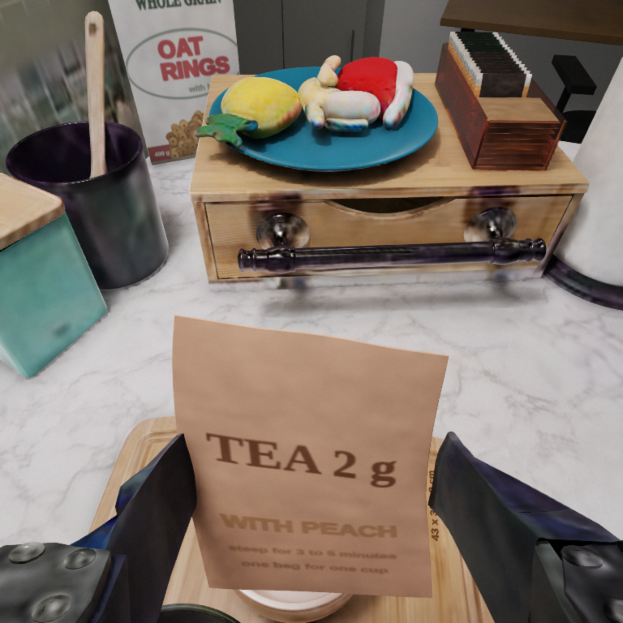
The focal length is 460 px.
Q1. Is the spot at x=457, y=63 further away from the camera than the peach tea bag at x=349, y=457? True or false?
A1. true

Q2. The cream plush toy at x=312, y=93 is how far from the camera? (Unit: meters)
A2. 0.525 meters, roughly.

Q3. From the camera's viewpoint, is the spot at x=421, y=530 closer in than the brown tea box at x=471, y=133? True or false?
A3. true

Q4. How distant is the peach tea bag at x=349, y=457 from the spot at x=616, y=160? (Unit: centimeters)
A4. Looks like 48.9 centimeters.

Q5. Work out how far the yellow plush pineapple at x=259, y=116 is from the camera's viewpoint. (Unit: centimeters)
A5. Estimated at 48.3 centimeters.

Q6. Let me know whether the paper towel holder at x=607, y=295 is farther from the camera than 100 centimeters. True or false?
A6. false

